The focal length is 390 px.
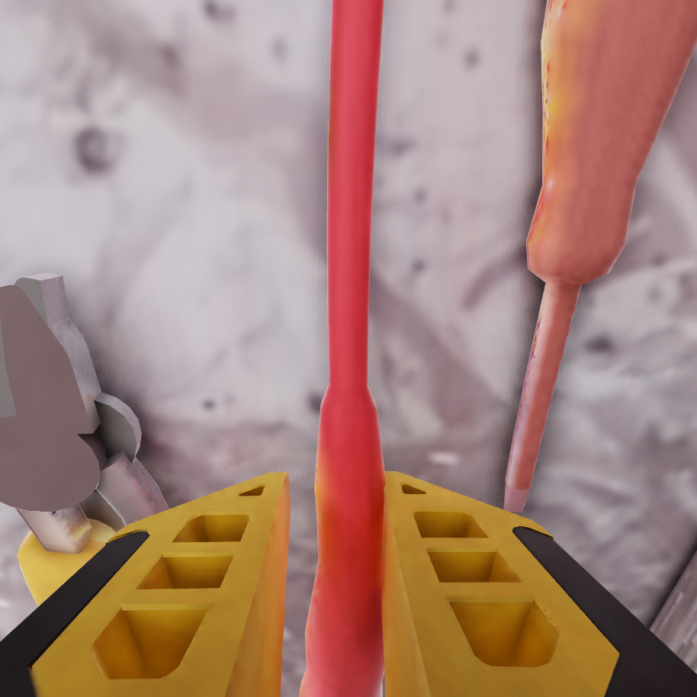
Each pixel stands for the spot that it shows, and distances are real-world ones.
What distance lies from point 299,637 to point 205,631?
0.120 m

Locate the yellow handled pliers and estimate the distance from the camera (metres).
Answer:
[43,392], 0.086 metres

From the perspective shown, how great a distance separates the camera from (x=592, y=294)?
10.3 cm

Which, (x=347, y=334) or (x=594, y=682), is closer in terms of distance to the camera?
(x=594, y=682)

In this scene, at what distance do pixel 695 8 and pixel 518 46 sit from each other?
0.031m

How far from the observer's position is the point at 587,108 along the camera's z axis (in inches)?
2.88

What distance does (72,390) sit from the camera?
8.7cm

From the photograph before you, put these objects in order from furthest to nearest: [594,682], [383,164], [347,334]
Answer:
[383,164], [347,334], [594,682]

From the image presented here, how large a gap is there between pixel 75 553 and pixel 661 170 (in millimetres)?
183

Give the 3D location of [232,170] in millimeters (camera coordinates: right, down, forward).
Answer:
(-27, -42, 93)

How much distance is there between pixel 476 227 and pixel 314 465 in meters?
0.080

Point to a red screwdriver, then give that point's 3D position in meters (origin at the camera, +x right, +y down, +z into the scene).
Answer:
(352,574), at (0.001, 0.048, 0.082)

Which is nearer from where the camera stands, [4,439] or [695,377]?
[4,439]

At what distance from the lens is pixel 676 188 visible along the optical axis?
0.314 ft

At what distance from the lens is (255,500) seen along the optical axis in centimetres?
7.4

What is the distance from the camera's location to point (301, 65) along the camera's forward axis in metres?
0.087

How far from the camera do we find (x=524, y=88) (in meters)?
0.089

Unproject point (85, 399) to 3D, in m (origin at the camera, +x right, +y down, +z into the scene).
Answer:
(-0.062, 0.012, 0.090)

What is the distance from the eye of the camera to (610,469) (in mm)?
118
